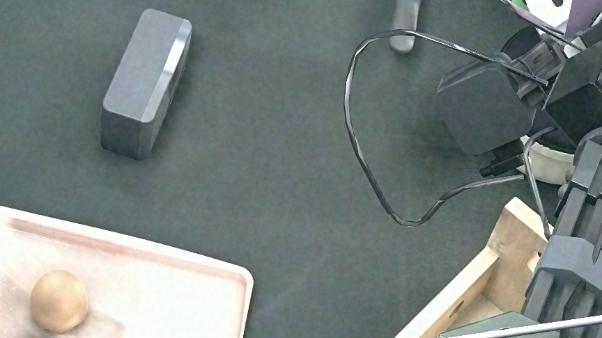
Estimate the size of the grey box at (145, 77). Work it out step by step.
Physical size: about 11.2 cm
Edge pixels: (115, 152), (172, 14)
Size in the image = sqrt((172 - 115)^2 + (152 - 14)^2) = 149 px
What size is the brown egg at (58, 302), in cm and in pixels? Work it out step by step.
Physical size: about 4.6 cm
Edge pixels: (58, 270), (58, 334)
Size in the image = 334 - 270 = 64 px
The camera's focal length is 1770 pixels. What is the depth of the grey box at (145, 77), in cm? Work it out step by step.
Depth = focal length * physical size / size in the image = 1770 * 11.2 / 149 = 133.0 cm
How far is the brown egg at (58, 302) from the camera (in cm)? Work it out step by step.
Depth = focal length * physical size / size in the image = 1770 * 4.6 / 64 = 127.2 cm
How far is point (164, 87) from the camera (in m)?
1.29
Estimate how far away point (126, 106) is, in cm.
127.3
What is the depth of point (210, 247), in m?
1.28
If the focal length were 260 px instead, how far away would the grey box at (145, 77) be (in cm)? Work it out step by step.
Depth = focal length * physical size / size in the image = 260 * 11.2 / 149 = 19.5 cm
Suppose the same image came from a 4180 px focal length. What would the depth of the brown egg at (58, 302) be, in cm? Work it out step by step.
Depth = focal length * physical size / size in the image = 4180 * 4.6 / 64 = 300.4 cm
